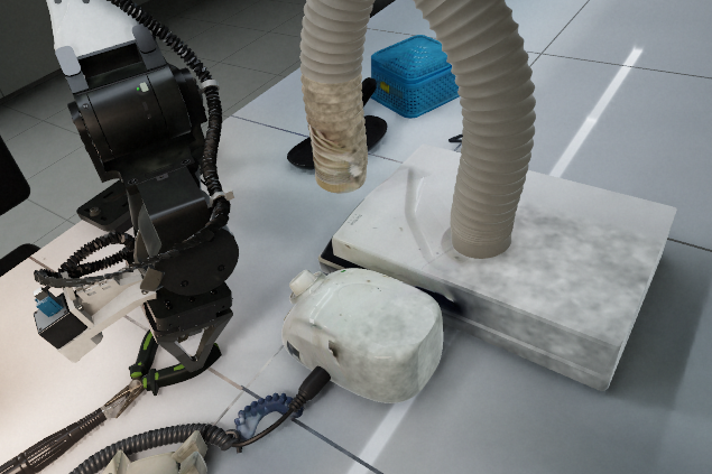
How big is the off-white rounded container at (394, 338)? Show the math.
Real size ≈ 14.5 cm
Opposite edges: (291, 303), (439, 362)
Apparent size = √((439 - 291)² + (362 - 303)²) = 159 px
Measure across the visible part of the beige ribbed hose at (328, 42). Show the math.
Real size ≈ 5.5 cm
Opposite edges: (301, 40), (364, 46)
Apparent size = √((364 - 301)² + (46 - 40)²) = 63 px
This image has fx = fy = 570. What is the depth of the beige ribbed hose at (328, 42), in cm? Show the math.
Distance from the camera = focal length · real size / apparent size = 570 · 5.5 / 63 = 49.8 cm
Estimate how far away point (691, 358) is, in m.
0.49
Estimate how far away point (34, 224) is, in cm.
206.2
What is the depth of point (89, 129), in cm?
37.6
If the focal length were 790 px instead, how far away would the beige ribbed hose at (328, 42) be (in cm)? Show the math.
Distance from the camera = focal length · real size / apparent size = 790 · 5.5 / 63 = 69.0 cm
